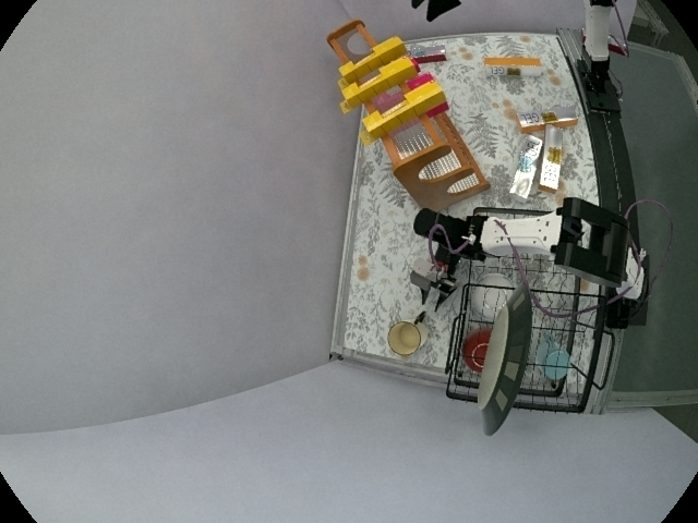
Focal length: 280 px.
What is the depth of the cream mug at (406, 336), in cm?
69.0
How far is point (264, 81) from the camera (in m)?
0.493
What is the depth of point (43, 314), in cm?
19.4
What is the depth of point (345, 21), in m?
0.730
